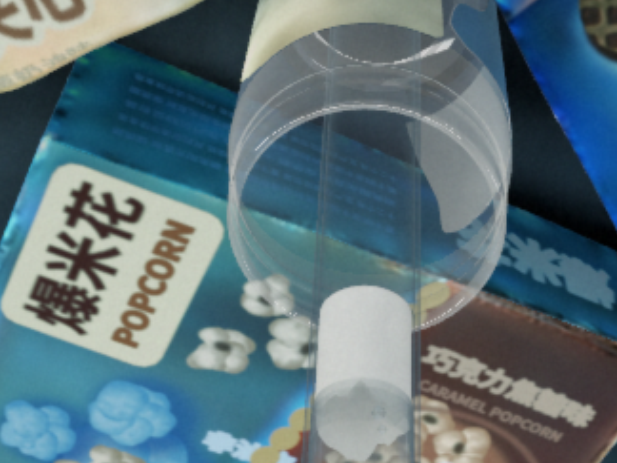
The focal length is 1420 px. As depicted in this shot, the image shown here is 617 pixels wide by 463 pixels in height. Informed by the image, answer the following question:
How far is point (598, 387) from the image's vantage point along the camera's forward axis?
1.164ft

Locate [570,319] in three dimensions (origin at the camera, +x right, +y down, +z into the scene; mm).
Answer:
(65, 22, 347)

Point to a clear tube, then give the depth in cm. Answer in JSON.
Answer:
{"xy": [368, 431], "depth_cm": 23.4}

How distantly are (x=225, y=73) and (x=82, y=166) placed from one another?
0.058 metres

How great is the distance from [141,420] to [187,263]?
0.050 m

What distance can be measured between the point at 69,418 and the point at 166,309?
44 millimetres

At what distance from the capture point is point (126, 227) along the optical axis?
0.340 meters

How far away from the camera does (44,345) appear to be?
14.15 inches

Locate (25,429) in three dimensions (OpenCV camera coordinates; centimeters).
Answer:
(-7.3, 5.2, 37.4)

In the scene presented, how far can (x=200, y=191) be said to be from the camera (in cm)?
33.4

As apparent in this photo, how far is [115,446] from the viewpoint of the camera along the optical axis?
37.5cm

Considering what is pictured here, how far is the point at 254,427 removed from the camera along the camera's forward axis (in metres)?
0.369

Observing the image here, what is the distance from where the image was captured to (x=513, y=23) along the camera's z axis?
307 millimetres

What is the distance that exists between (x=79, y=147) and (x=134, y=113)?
23 mm

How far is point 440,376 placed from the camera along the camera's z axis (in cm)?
35.6
